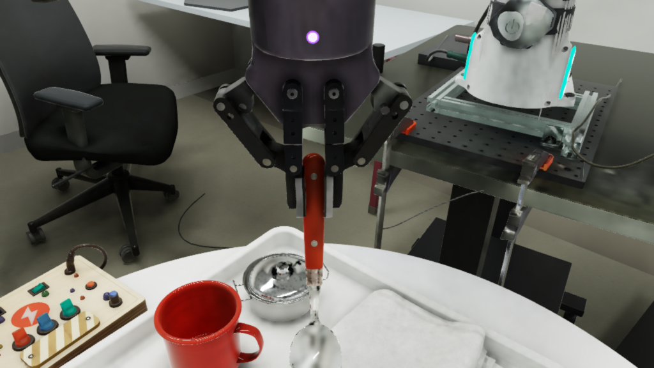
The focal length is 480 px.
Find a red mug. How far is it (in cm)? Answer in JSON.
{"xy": [202, 314], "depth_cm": 56.7}
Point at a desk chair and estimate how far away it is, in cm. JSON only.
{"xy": [58, 64], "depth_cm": 179.6}
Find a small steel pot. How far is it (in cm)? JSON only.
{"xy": [299, 308], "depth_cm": 59.7}
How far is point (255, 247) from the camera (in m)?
0.691
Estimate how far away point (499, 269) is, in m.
1.388
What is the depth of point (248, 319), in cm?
60.5
